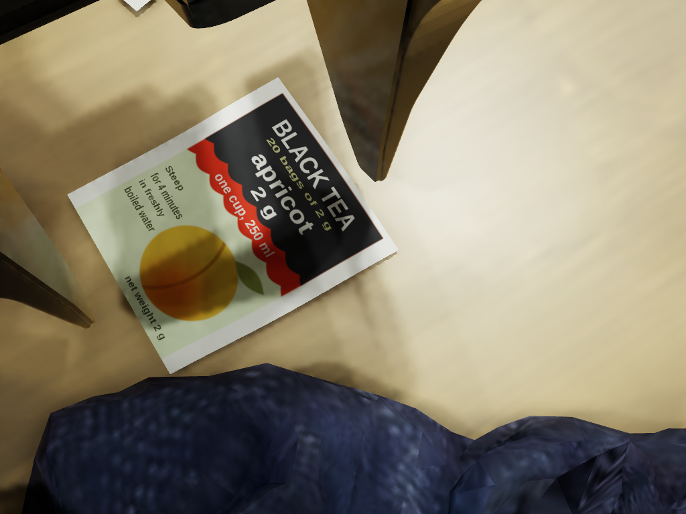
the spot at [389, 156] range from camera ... 22 cm.
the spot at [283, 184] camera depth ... 25 cm.
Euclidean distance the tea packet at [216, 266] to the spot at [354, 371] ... 4 cm.
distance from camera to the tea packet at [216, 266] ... 24 cm.
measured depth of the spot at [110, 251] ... 24 cm.
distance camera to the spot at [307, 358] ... 24 cm.
